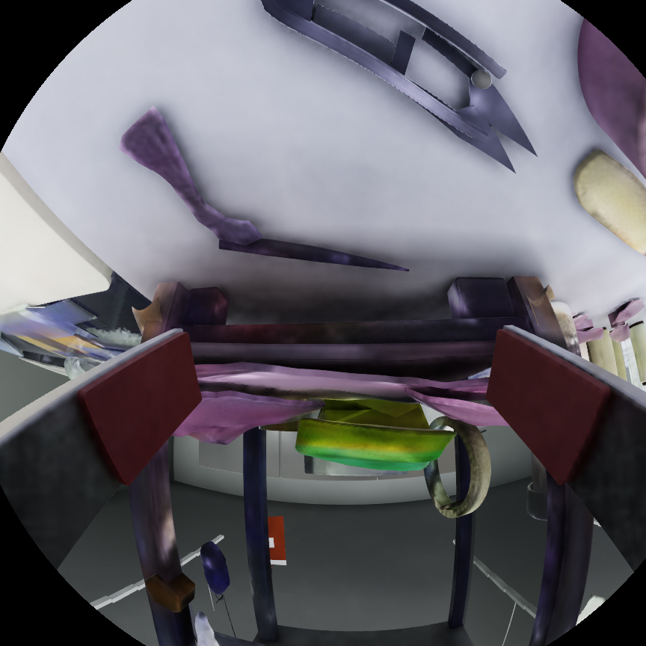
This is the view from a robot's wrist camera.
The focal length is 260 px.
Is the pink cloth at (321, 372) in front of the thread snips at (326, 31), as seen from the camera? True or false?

False

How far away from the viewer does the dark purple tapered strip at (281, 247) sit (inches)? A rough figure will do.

5 inches or so.

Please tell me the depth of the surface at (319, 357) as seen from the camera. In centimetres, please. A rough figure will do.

The surface at (319, 357) sits about 14 centimetres away.

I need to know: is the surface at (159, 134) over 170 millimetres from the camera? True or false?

False

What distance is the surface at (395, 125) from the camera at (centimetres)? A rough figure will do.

Approximately 7 centimetres.

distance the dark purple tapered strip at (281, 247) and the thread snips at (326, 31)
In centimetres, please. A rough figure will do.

That's roughly 11 centimetres.

